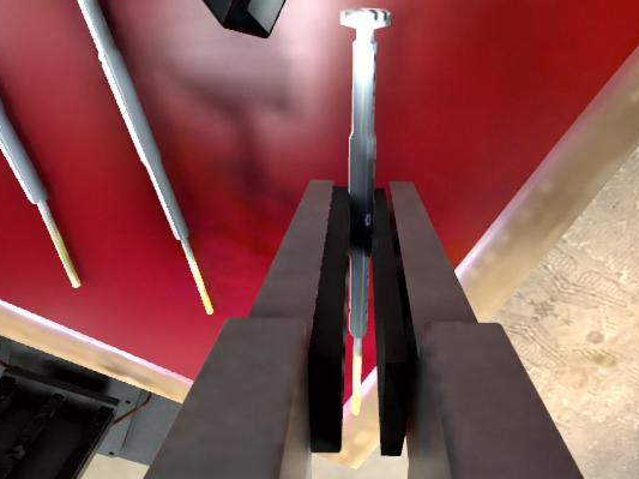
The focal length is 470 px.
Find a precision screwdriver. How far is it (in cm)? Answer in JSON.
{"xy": [362, 89], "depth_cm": 6.9}
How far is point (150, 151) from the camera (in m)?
0.103
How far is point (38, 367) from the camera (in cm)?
62.1
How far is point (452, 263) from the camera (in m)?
0.121
